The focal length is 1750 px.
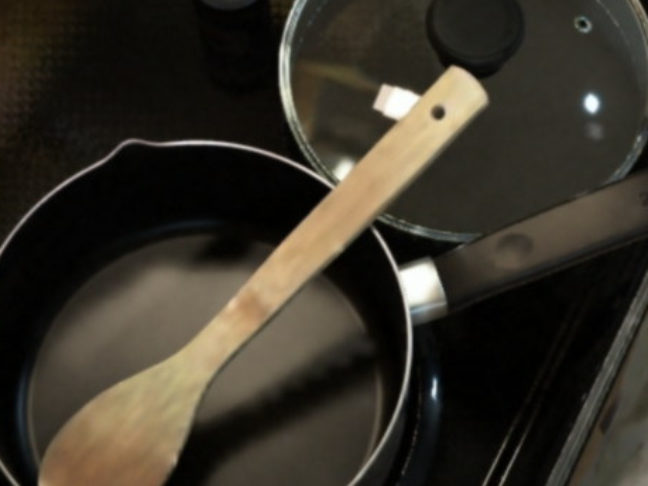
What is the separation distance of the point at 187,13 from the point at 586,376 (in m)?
0.31

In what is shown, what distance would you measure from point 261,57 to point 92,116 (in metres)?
0.10

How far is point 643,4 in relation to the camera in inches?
39.27

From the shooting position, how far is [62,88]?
0.98 m

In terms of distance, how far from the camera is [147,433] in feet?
2.78

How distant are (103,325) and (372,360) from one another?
0.459 feet

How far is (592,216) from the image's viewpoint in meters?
0.83

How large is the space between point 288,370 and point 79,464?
0.385ft

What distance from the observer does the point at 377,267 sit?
33.96 inches

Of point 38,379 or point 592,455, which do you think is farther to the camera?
point 592,455

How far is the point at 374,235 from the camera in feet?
2.73

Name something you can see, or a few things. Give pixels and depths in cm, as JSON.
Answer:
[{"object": "wooden spoon", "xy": [136, 440], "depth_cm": 84.8}]

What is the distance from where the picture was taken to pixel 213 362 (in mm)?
839

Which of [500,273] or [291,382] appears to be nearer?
[500,273]

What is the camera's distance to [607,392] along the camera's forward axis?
3.748 feet

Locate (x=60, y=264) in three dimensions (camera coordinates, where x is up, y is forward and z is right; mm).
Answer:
(-11, 905, -136)

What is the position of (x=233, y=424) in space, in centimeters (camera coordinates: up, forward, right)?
(-9.2, 88.7, -4.6)

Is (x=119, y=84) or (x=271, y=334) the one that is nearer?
(x=271, y=334)
